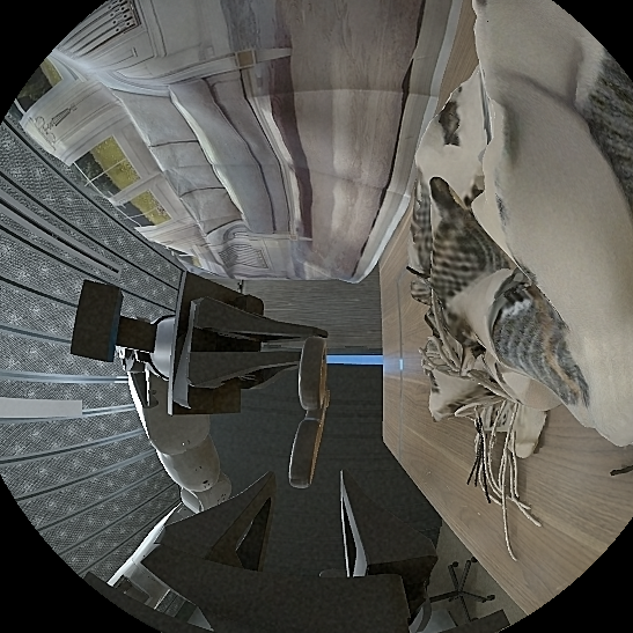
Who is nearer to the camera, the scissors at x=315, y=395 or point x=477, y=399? the scissors at x=315, y=395
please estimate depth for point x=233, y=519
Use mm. approx. 66 mm
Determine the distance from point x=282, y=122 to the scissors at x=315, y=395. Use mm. approx. 392 mm
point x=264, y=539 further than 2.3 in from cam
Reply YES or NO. YES
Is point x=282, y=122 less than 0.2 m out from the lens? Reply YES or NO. NO
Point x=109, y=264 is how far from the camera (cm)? approx. 123.4 cm
